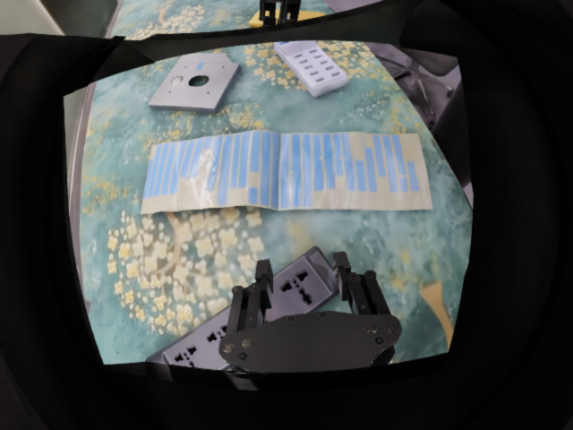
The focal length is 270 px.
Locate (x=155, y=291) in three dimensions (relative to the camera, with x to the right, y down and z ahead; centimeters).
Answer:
(-15.6, 9.1, 28.1)

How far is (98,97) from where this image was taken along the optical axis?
409 mm

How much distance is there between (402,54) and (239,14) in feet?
4.744

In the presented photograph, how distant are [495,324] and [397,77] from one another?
59.18 inches

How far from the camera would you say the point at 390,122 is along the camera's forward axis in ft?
1.072

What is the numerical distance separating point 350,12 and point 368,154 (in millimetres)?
319

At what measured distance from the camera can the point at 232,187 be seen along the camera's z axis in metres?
0.294

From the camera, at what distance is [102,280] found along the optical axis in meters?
0.289

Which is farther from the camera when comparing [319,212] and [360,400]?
[319,212]

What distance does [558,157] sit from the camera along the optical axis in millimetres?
9

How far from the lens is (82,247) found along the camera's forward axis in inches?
12.09

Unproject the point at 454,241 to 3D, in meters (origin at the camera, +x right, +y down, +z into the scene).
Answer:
(0.198, 0.031, 0.270)

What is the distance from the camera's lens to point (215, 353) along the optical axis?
230mm

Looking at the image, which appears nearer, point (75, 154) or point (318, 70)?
point (318, 70)

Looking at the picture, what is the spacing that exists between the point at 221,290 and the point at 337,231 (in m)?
0.142

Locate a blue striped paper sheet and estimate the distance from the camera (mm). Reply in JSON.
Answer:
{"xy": [315, 174], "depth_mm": 306}

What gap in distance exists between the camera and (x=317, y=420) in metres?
0.014

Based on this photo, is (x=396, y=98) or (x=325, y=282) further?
(x=396, y=98)

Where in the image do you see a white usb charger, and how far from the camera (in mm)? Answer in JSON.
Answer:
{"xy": [323, 81], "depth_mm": 332}
